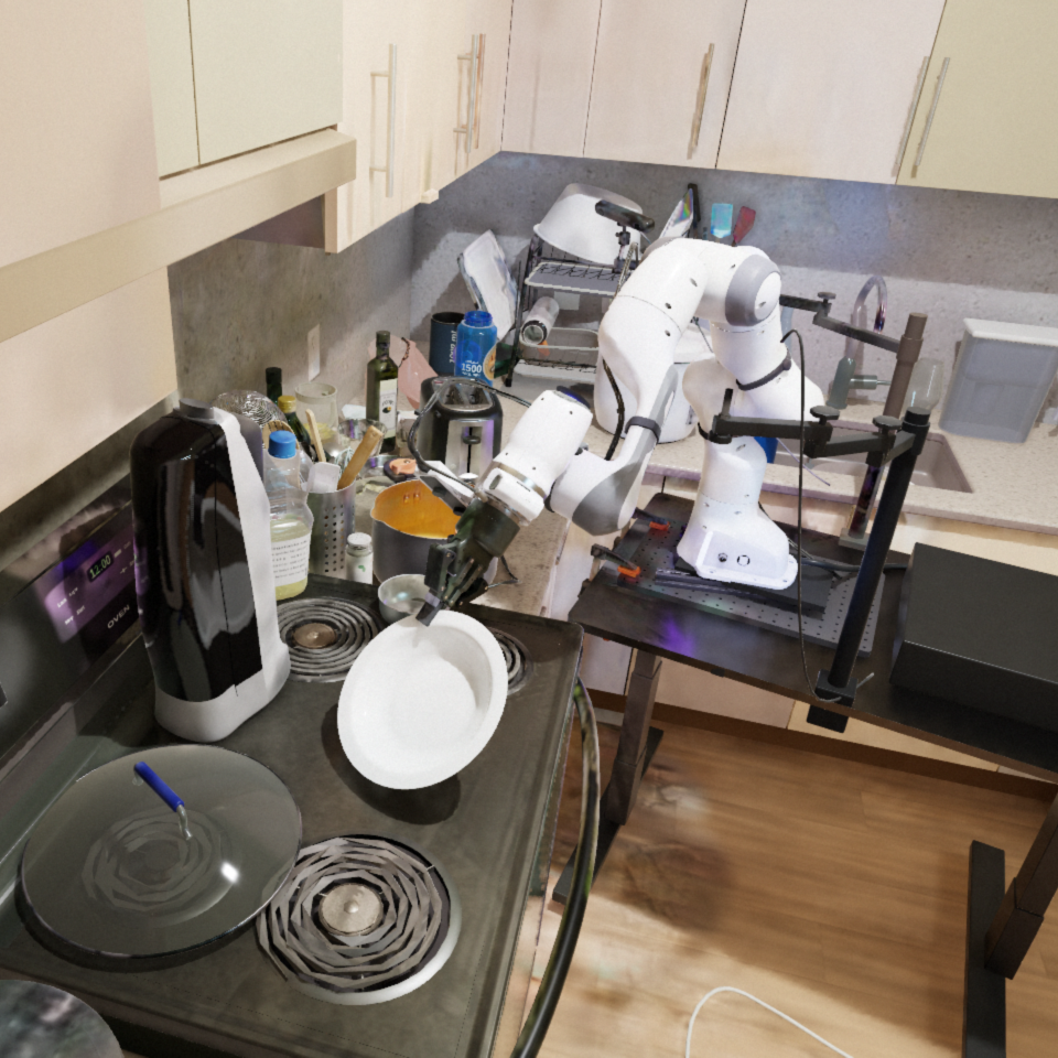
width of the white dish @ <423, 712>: 23.5 centimetres
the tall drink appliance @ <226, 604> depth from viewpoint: 116.8 centimetres
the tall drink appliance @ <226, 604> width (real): 17.4 centimetres
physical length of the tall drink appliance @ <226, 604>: 44.1 centimetres
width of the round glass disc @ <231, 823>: 30.0 centimetres
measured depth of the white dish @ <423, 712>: 119.7 centimetres
